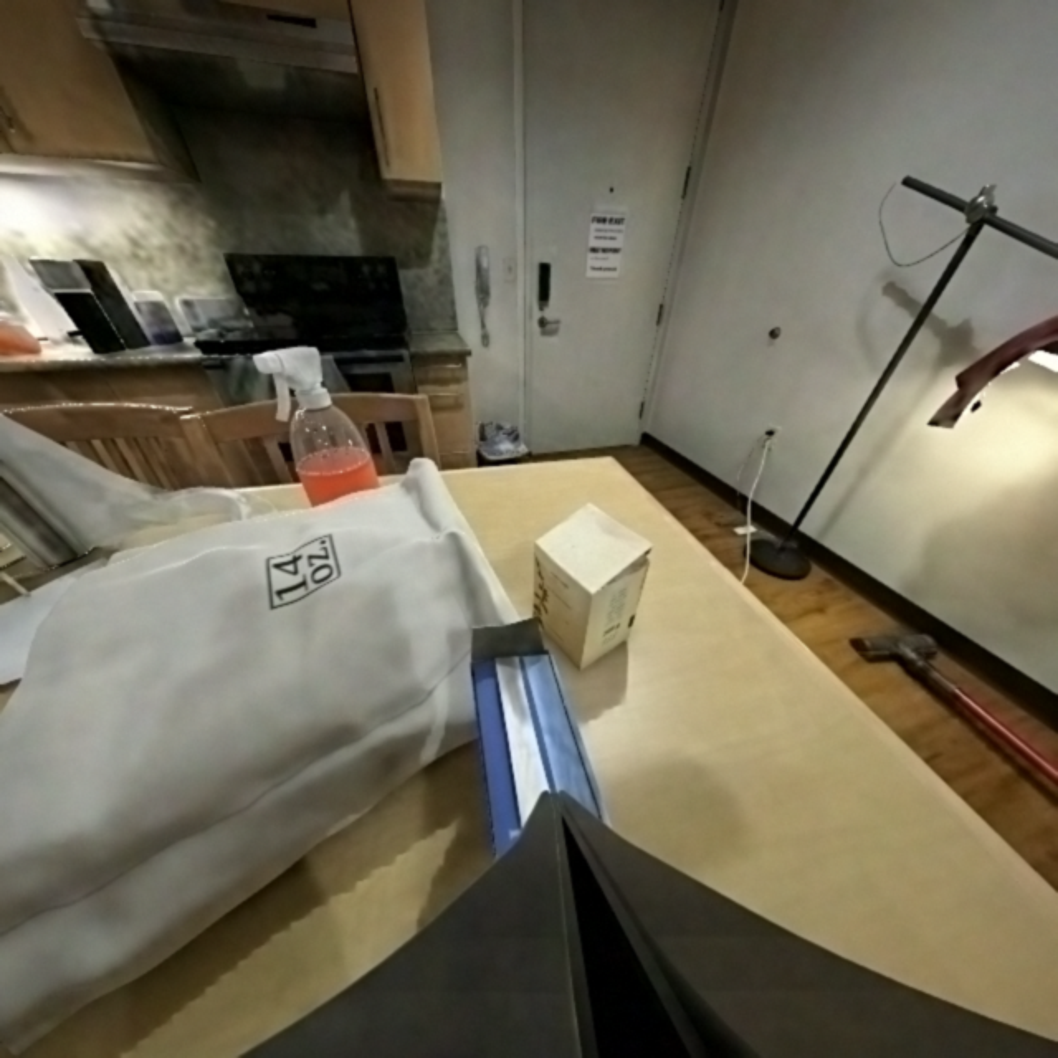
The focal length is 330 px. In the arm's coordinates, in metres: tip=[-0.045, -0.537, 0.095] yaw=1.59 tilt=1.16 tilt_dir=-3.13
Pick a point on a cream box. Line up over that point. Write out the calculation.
Cream box: at (587, 546)
Where the gripper would land: (542, 871)
Gap right in the picture ≈ 0.047 m
Gap up in the picture ≈ 0.205 m
Picture right, in the arm's axes = (cos(yaw), sin(yaw)) = (cos(1.59), sin(1.59)) = (-0.019, 1.000)
Picture up, in the arm's axes = (-sin(yaw), cos(yaw)) = (-1.000, -0.019)
Move = gap right × picture right + gap up × picture up = 0.047 × (-0.019, 1.000) + 0.205 × (-1.000, -0.019) = (-0.206, 0.043) m
Goal = tip + move = (-0.045, -0.537) + (-0.206, 0.043) = (-0.251, -0.494) m
Length of the move = √((-0.206)² + 0.043²) = 0.210 m
Already lined up (within 0.02 m)? 0.210 ≥ 0.02, so no
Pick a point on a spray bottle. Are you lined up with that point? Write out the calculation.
Spray bottle: at (339, 455)
Where the gripper would land: (542, 871)
Gap right in the picture ≈ -0.222 m
Gap up in the picture ≈ 0.335 m
Picture right, in the arm's axes = (cos(yaw), sin(yaw)) = (cos(1.59), sin(1.59)) = (-0.019, 1.000)
Picture up, in the arm's axes = (-sin(yaw), cos(yaw)) = (-1.000, -0.019)
Move = gap right × picture right + gap up × picture up = -0.222 × (-0.019, 1.000) + 0.335 × (-1.000, -0.019) = (-0.331, -0.228) m
Goal = tip + move = (-0.045, -0.537) + (-0.331, -0.228) = (-0.376, -0.765) m
Length of the move = √((-0.331)² + (-0.228)²) = 0.402 m
Lined up (within 0.02 m)? 0.402 ≥ 0.02, so no
